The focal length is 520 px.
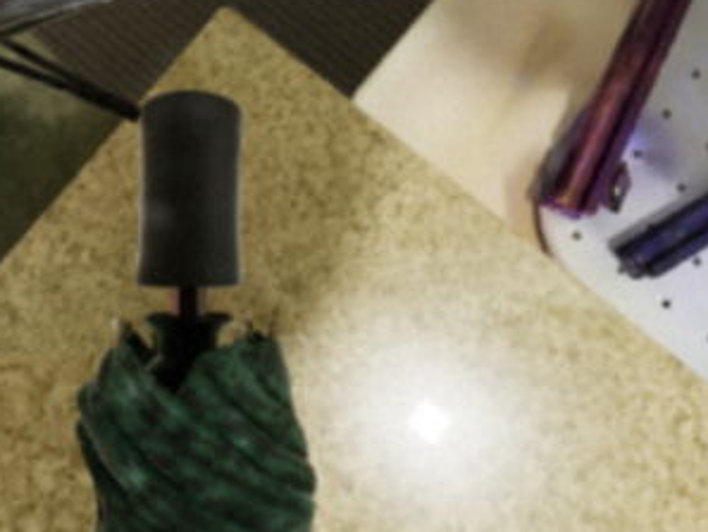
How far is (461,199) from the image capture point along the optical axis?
0.925ft

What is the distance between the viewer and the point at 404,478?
26.6cm

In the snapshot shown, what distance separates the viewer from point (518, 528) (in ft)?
0.911

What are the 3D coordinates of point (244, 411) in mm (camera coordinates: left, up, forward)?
(31, -39, 136)

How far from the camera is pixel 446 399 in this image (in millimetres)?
273

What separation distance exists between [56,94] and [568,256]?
1.437ft

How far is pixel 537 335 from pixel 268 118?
17.3 cm

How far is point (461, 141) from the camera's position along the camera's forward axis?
0.432 m

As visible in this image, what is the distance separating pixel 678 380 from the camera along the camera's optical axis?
30.2cm

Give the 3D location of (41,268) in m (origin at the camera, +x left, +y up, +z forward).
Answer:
(0.157, -0.001, 0.228)

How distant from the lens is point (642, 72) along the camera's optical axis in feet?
1.433

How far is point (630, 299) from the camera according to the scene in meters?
0.444

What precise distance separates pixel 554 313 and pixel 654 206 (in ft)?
0.706

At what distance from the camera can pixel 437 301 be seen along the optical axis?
0.276m

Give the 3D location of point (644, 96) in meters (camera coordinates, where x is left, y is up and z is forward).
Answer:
(-0.195, 0.123, 0.429)
